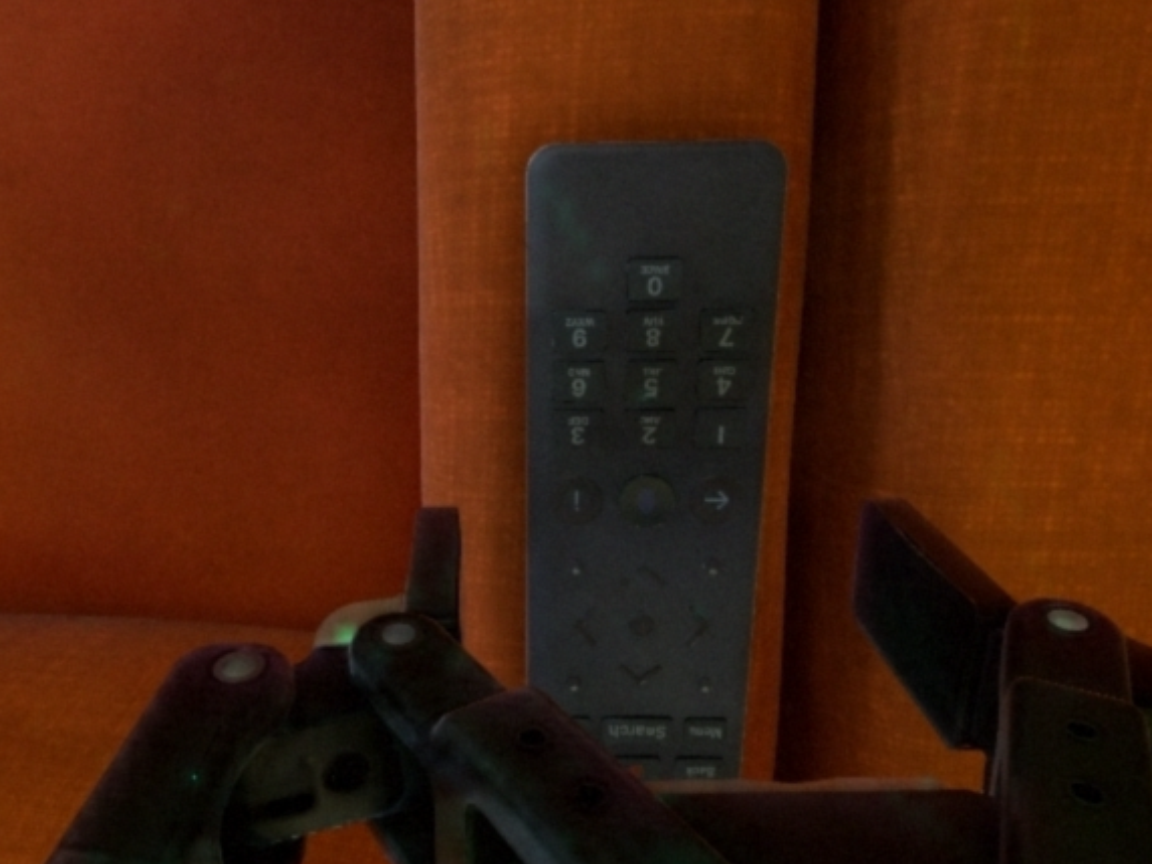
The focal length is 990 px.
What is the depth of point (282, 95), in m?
0.41
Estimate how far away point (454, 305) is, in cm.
21.8
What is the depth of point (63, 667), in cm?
37.4
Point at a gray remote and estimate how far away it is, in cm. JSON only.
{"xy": [631, 373], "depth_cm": 18.2}
